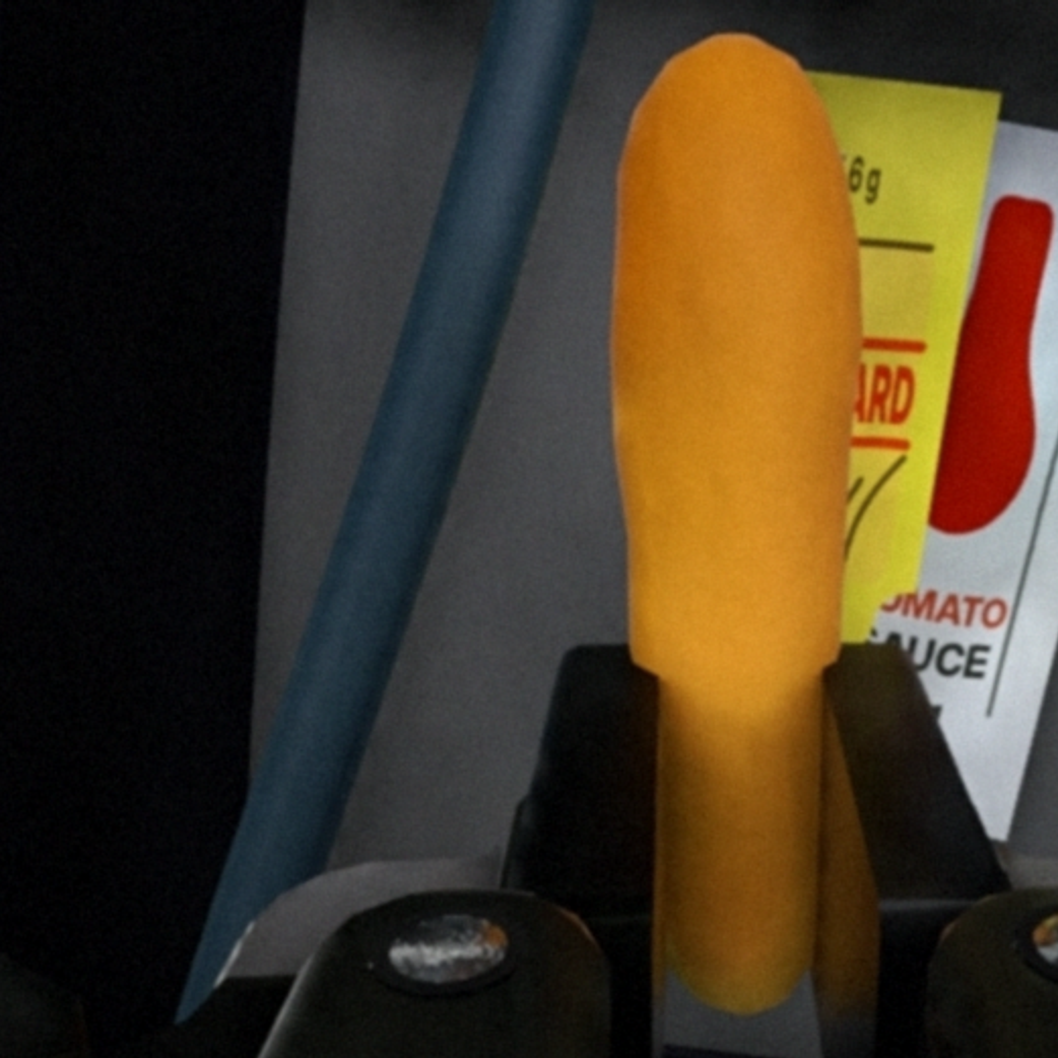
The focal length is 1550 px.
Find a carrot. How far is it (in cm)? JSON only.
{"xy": [699, 504], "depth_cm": 9.1}
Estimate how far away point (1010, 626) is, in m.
0.181
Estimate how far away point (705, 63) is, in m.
0.089
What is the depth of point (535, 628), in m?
0.183
